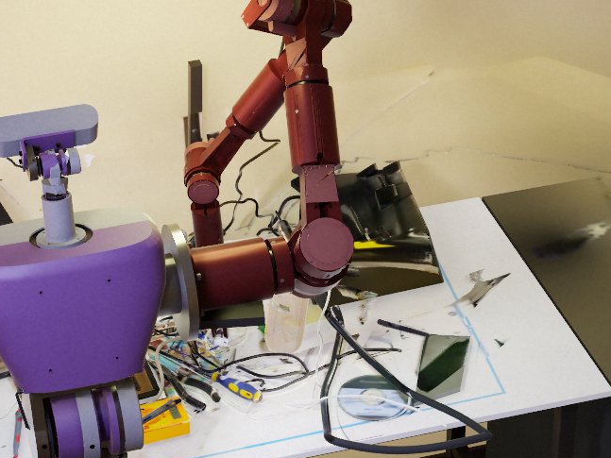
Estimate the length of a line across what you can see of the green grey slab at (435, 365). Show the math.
True size: about 7.7 cm
Edge pixels: (420, 363), (464, 370)
Size in the image = sqrt((464 - 420)^2 + (370 - 363)^2) = 45 px
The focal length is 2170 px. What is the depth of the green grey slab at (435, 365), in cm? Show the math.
Distance = focal length * true size / size in the image = 2170 * 7.7 / 45 = 371.3 cm
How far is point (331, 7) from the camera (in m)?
3.261
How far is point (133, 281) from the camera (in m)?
3.080
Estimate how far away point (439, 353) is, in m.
3.710
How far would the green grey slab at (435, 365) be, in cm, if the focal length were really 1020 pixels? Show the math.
Distance = focal length * true size / size in the image = 1020 * 7.7 / 45 = 174.5 cm
